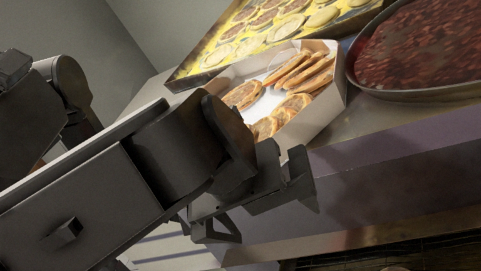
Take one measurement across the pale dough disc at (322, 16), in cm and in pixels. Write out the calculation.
Real size ≈ 8.3 cm
Endpoints: (303, 28), (337, 8)
Size in pixels = √((337 − 303)² + (28 − 8)²) = 39 px
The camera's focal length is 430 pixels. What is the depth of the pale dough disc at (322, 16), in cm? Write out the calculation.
Distance from the camera = focal length × real size / size in pixels = 430 × 8.3 / 39 = 91.5 cm
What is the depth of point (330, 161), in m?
0.604
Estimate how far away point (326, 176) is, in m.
0.623
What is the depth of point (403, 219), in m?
0.635
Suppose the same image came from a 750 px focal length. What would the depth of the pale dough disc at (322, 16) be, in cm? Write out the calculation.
Distance from the camera = focal length × real size / size in pixels = 750 × 8.3 / 39 = 159.6 cm
